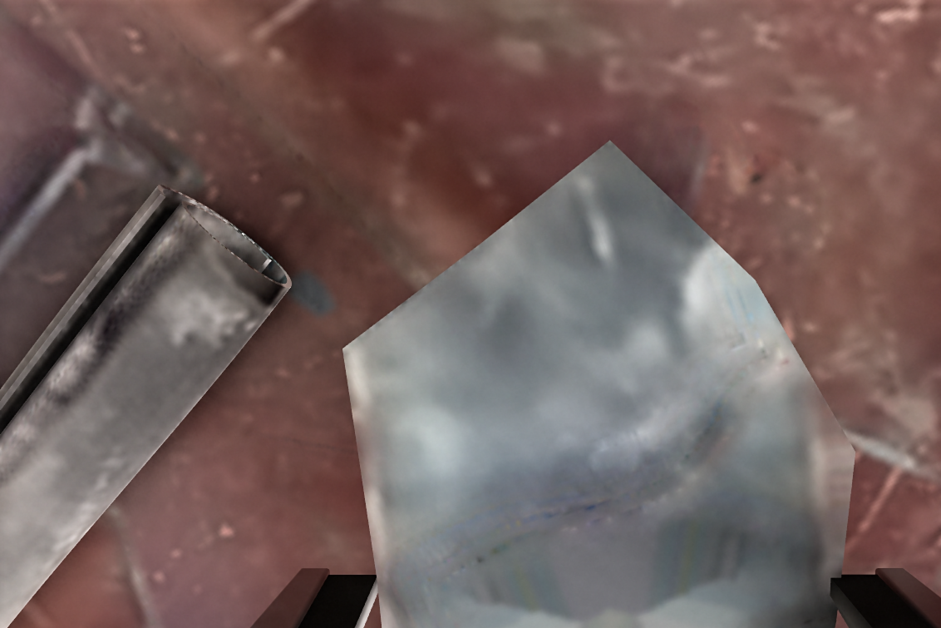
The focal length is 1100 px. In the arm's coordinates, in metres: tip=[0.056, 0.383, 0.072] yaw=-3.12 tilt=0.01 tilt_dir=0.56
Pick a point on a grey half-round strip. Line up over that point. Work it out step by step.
Grey half-round strip: pixel (146, 366)
Going straight down, the gripper lands at: (588, 548)
Offset right in the picture ≈ -0.075 m
Offset up in the picture ≈ 0.039 m
Picture right, in the arm's axes = (cos(yaw), sin(yaw)) = (cos(-3.12), sin(-3.12)) = (-1.000, -0.022)
Picture up, in the arm's axes = (-sin(yaw), cos(yaw)) = (0.022, -1.000)
Move = offset right × picture right + offset up × picture up = -0.075 × (-1.000, -0.022) + 0.039 × (0.022, -1.000) = (0.076, -0.037) m
New position = tip + move = (0.056, 0.383) + (0.076, -0.037) = (0.132, 0.346) m
Length of the move = √(0.076² + (-0.037)²) = 0.085 m
Lined up before moving (within 0.02 m)? 0.085 ≥ 0.02, so no
